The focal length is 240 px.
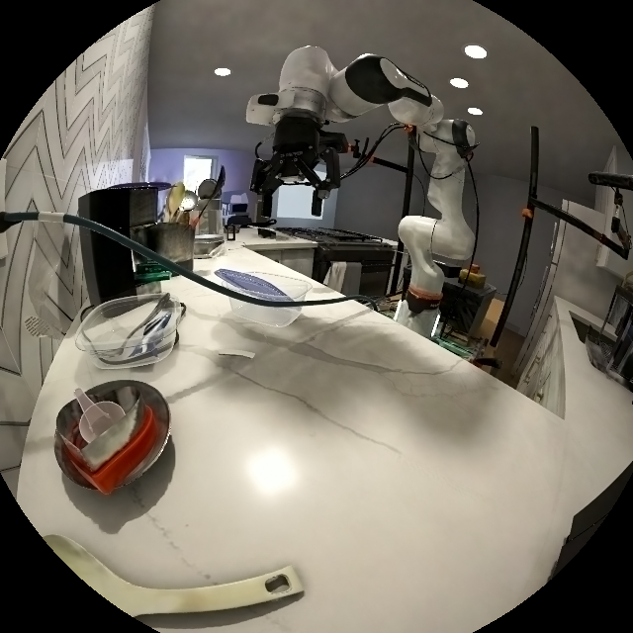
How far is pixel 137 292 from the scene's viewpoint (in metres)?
0.414

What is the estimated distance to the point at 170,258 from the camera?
58.7cm

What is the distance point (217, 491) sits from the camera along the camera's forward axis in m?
0.149

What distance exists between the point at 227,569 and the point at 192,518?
0.159ft

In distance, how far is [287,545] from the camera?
0.384 ft

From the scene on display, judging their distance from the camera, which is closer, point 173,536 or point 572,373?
point 173,536

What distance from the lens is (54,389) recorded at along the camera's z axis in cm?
17.8

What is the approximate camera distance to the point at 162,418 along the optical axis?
0.591 feet

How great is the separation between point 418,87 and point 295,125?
0.286 metres

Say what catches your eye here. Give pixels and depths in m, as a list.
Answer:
- pale spoon (292, 577): 0.089 m
- power cord (150, 253): 0.204 m

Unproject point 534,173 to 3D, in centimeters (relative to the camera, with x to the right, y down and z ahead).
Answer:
(75.3, -49.3, 48.9)

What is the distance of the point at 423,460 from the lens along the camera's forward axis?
0.193 meters

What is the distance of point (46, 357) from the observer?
20.2cm

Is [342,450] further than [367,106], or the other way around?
[367,106]

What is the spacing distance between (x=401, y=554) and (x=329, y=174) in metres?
0.421

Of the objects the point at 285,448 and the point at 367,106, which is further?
the point at 367,106

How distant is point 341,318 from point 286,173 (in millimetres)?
284

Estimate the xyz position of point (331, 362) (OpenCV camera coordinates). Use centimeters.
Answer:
(2.2, 6.5, 33.7)
